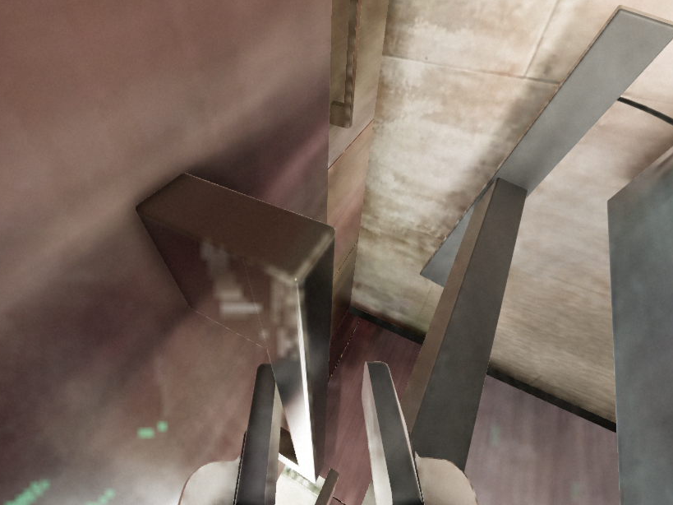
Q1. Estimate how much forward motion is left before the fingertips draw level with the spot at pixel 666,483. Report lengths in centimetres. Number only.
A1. 7.3

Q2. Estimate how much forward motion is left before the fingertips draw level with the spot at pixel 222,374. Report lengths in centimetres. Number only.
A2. 0.8

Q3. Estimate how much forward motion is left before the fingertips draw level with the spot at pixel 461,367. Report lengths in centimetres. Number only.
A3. 18.9

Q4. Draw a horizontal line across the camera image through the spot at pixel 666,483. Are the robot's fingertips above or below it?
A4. above

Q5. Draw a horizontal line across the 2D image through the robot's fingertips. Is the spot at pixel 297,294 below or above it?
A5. above

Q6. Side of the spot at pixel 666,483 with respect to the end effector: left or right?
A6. right

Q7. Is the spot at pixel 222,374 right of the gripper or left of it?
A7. left

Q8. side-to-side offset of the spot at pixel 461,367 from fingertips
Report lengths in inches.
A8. 6.7 to the right

